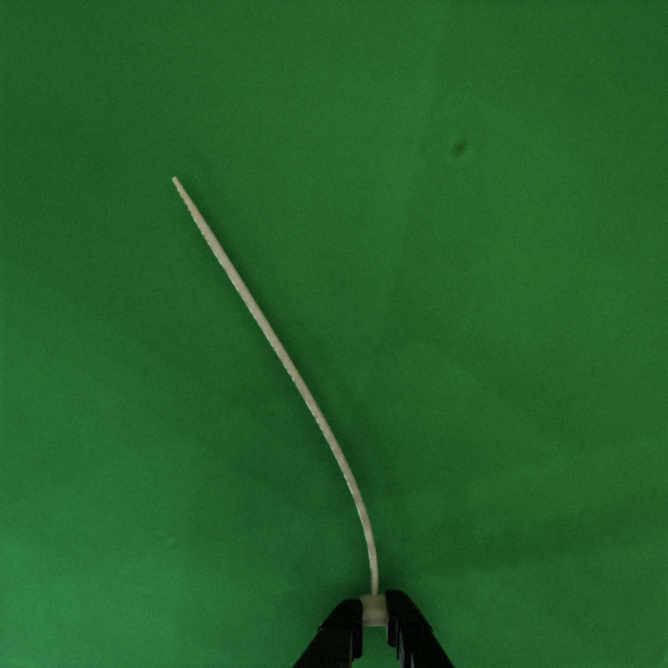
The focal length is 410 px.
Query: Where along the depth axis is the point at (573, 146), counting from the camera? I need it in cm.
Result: Roughly 8.9 centimetres.
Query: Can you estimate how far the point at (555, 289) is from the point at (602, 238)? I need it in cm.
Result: Roughly 1.5 centimetres.
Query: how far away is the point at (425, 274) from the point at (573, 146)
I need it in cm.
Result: Roughly 4.1 centimetres.
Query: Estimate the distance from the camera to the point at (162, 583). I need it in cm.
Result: Roughly 11.7 centimetres.
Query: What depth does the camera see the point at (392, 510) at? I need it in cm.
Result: Roughly 11.4 centimetres.
